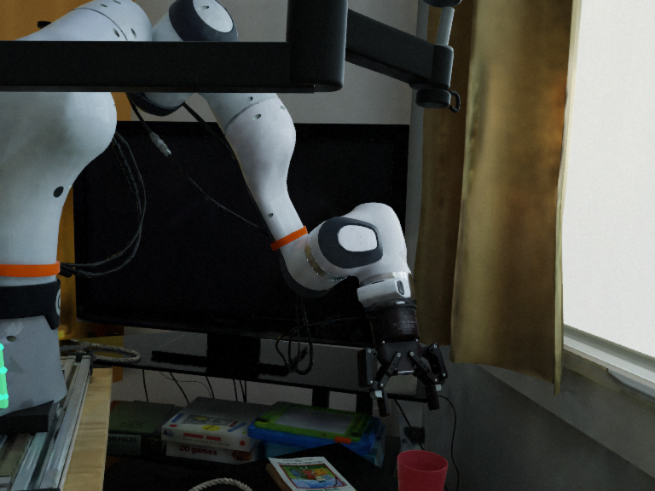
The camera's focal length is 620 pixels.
pixel 518,165 camera range: 1.22 meters
the green box at 145,420 camera range: 1.80 meters
pixel 340,155 camera range: 1.71 meters
pixel 5,5 camera range: 1.93 meters
